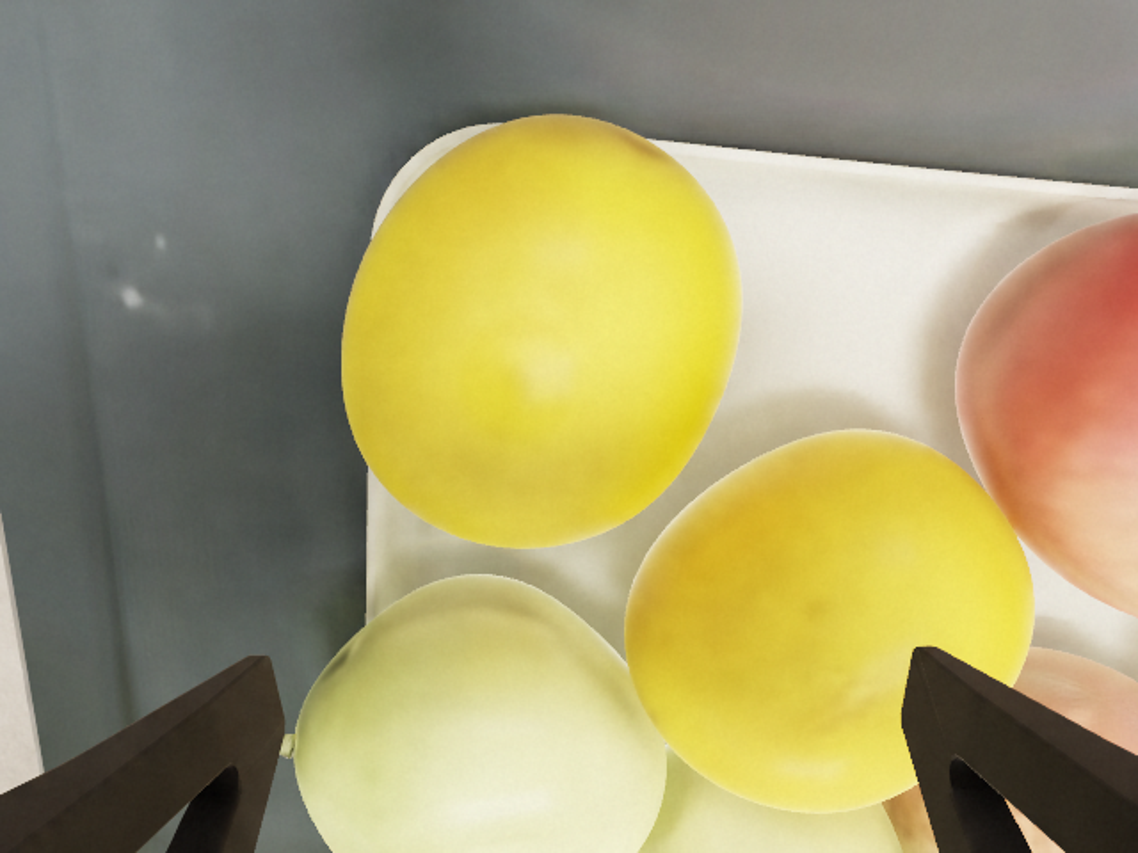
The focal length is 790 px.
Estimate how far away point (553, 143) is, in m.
0.14
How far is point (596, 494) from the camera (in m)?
0.14
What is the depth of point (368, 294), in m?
0.14
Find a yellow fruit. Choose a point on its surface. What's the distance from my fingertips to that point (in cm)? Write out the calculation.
Where the fingertips would meet: pixel (589, 685), depth ≈ 11.3 cm
Yellow fruit: pixel (729, 677), depth ≈ 15.8 cm
Forward = object depth - fingertip depth = 15.8 - 11.3 = 4.5 cm
Right of the fingertips ≈ 2.9 cm
Down from the fingertips ≈ 1.3 cm
Total distance = √(forward² + right² + down²) = √(4.5² + 2.9² + 1.3²) = 5.5 cm
